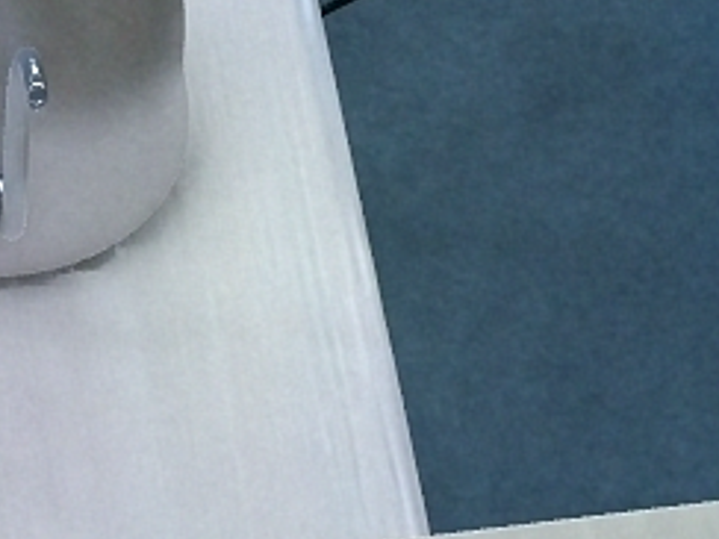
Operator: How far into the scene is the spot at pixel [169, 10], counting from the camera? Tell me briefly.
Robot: The depth of the spot at pixel [169, 10] is 2.11 metres.
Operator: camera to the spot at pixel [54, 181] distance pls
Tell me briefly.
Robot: The depth of the spot at pixel [54, 181] is 2.10 metres.
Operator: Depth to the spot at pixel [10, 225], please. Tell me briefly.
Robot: The distance from the camera to the spot at pixel [10, 225] is 2.05 metres.
